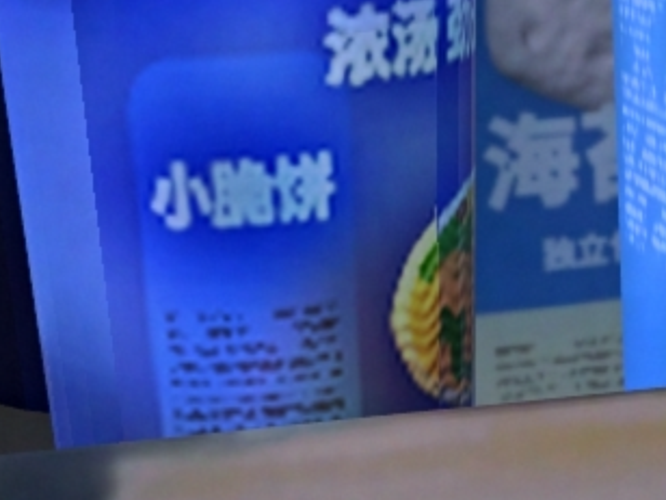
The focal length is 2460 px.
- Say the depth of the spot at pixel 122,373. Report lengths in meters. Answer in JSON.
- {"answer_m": 0.433}
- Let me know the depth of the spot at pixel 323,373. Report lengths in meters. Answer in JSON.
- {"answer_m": 0.427}
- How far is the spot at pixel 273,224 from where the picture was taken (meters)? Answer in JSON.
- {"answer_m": 0.419}
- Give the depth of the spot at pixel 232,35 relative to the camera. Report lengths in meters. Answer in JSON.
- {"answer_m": 0.410}
